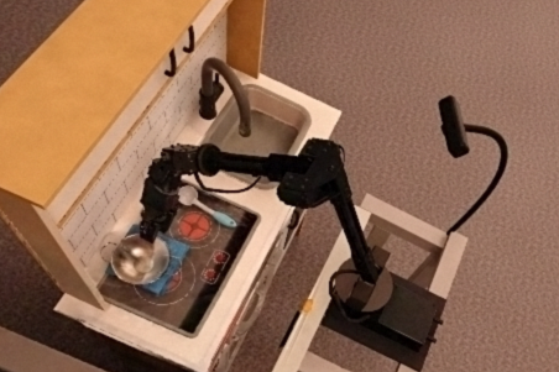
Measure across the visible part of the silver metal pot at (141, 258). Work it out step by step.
True span ≈ 9.3 cm
Opposite edges: (132, 233), (149, 282)
Span in the image = √((149 - 132)² + (282 - 233)²) = 52 px
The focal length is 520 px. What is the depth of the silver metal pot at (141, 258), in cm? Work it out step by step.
Distance from the camera = focal length · true span / span in the image = 520 · 9.3 / 52 = 93.0 cm
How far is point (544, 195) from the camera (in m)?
2.08
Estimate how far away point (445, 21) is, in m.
2.35
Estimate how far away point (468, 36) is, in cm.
234.2
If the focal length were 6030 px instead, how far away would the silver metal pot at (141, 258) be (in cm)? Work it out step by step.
Distance from the camera = focal length · true span / span in the image = 6030 · 9.3 / 52 = 1078.4 cm
